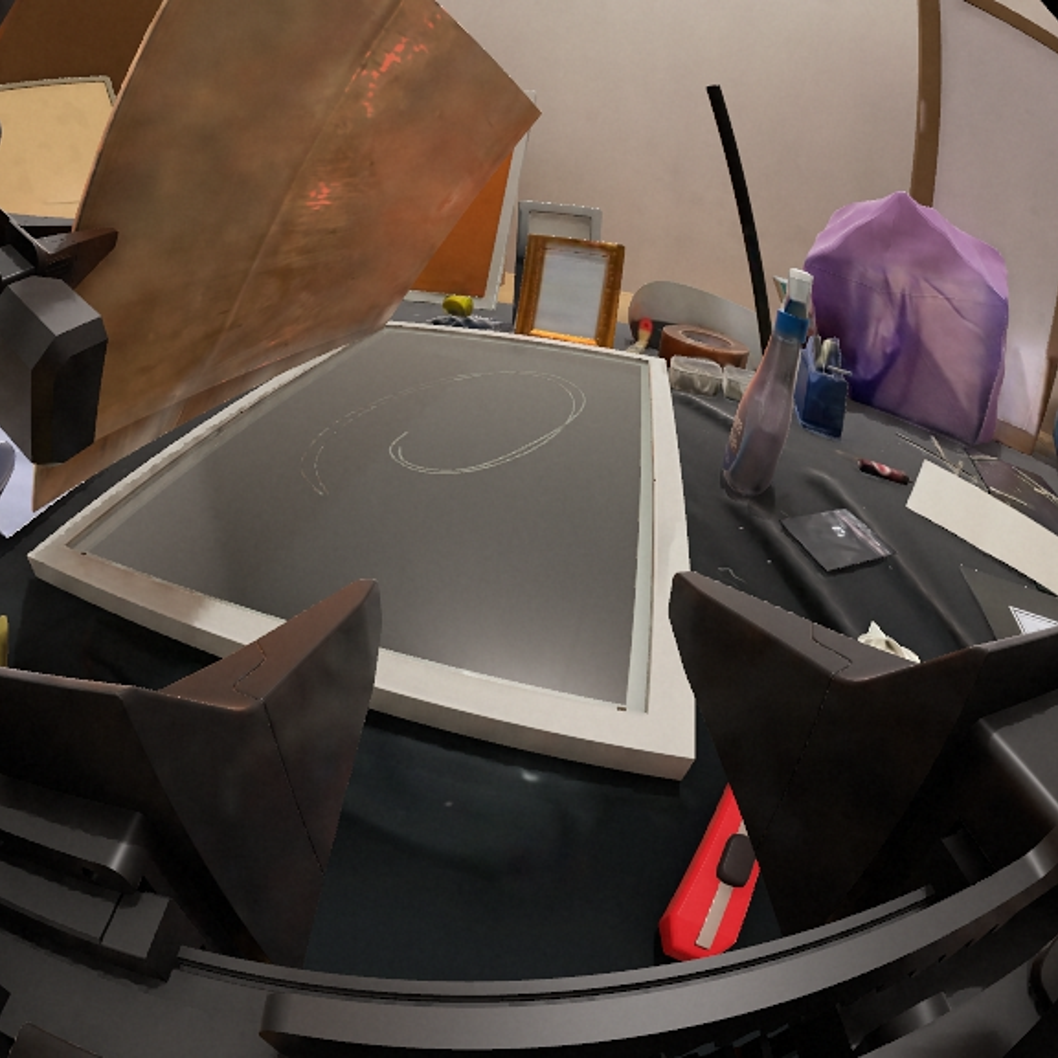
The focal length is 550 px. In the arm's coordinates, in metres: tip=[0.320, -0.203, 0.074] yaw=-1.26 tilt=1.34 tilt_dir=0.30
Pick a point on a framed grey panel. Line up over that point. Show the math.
Framed grey panel: at (540, 452)
Where the gripper would land: (483, 861)
Error right in the image ≈ 0.052 m
Error up in the image ≈ 0.333 m
Image right, in the arm's axes = (cos(yaw), sin(yaw)) = (cos(-1.26), sin(-1.26)) = (0.306, -0.952)
Image up, in the arm's axes = (-sin(yaw), cos(yaw)) = (0.952, 0.306)
Move = error right · image right + error up · image up = 0.052 · (0.306, -0.952) + 0.333 · (0.952, 0.306) = (0.333, 0.052) m
New position = tip + move = (0.320, -0.203) + (0.333, 0.052) = (0.653, -0.151) m
Distance to move = √(0.333² + 0.052²) = 0.337 m
Already lined up (within 0.02 m)? 0.337 ≥ 0.02, so no
